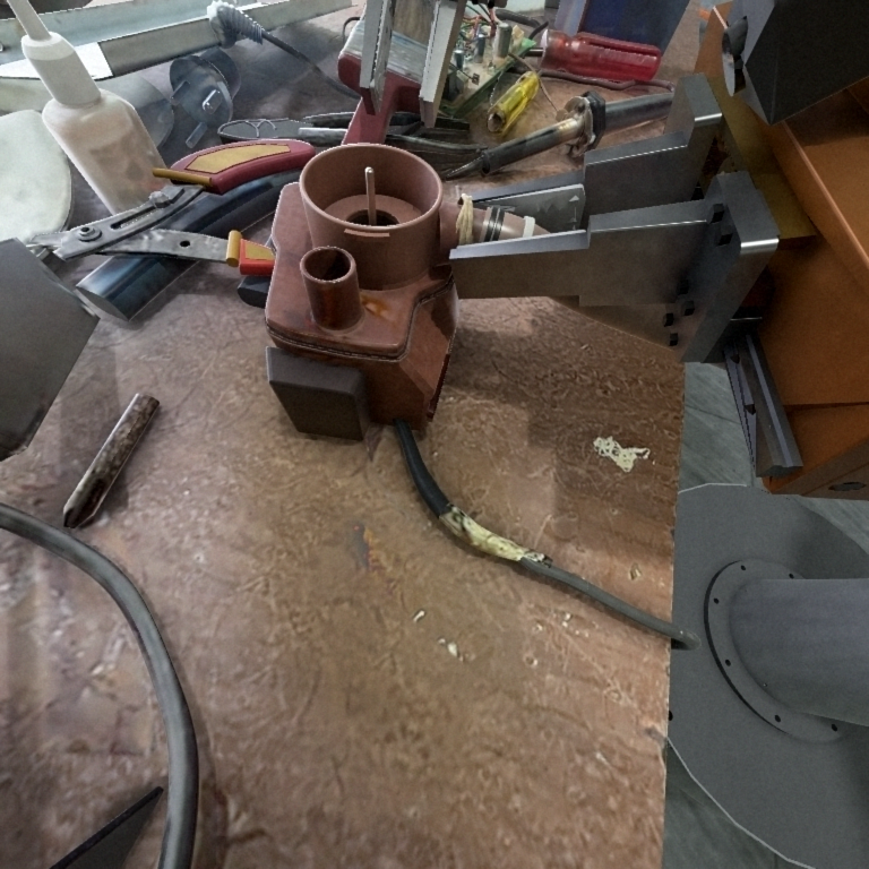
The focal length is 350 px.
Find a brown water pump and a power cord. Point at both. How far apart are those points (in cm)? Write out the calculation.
Brown water pump: at (373, 345), depth ≈ 10.9 cm
Power cord: at (456, 522), depth ≈ 12.6 cm
Difference across the image ≈ 6.5 cm
Depth difference = 12.6 − 10.9 = 1.7 cm
Straight-line distance = √(difference across the image² + depth difference²) = √(6.5² + 1.7²) = 6.7 cm
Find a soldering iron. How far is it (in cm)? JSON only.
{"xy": [577, 114], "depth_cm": 24.2}
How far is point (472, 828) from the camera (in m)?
0.10
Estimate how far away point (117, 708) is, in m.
0.10
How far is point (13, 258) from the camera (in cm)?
12.6
